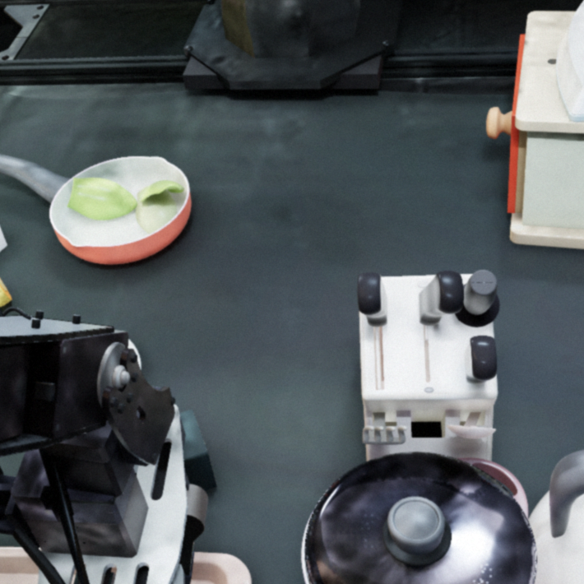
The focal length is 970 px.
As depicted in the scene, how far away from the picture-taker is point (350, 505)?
0.510 meters

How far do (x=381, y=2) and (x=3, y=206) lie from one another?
41.7cm

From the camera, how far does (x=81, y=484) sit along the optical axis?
412mm

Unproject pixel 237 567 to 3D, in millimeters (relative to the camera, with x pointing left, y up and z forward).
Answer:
(31, -154, 554)

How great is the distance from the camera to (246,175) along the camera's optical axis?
832mm

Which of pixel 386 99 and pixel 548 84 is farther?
pixel 386 99

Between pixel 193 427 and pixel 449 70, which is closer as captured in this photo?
pixel 193 427

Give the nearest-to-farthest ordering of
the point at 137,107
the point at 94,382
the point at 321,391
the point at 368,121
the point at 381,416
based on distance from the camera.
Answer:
the point at 94,382 < the point at 381,416 < the point at 321,391 < the point at 368,121 < the point at 137,107

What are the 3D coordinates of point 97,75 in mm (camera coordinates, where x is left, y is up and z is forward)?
(198, 221, 967)

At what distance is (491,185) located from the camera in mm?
789

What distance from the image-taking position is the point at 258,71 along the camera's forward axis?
0.886m

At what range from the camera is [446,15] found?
39.00 inches

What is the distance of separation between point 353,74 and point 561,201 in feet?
0.817

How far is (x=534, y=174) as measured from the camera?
700 millimetres

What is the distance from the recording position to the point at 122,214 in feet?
2.621

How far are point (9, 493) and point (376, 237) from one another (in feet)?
1.309

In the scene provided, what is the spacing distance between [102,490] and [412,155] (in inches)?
19.58

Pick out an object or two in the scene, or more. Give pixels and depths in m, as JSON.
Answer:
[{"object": "dark pot lid", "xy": [464, 541], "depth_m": 0.488}]
